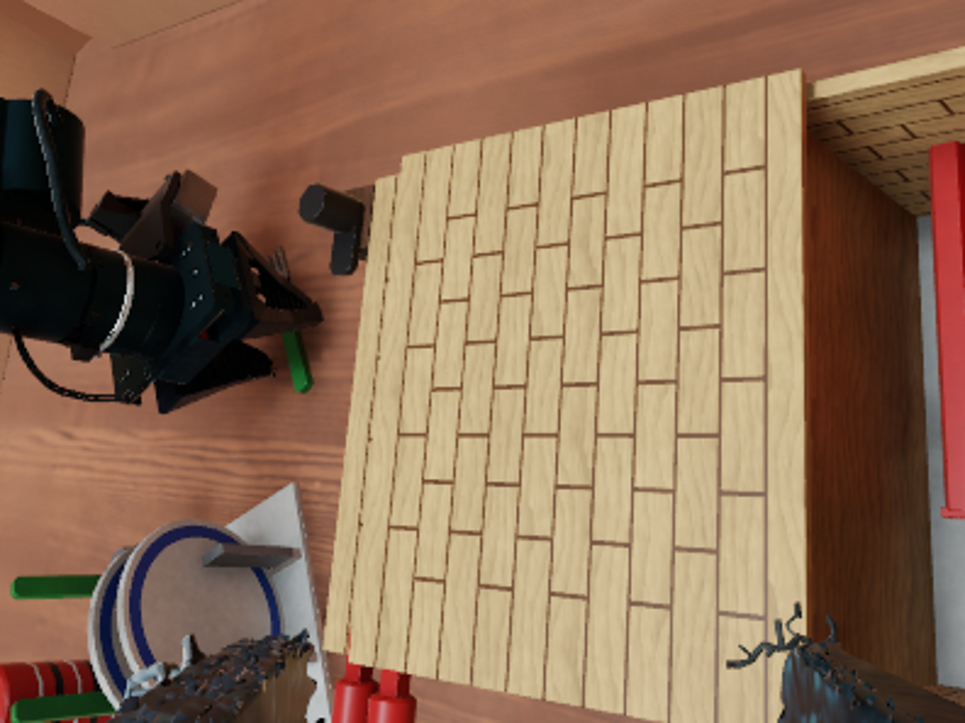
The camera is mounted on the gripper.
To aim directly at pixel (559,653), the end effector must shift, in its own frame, down.
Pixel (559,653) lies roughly 226mm from the fingertips.
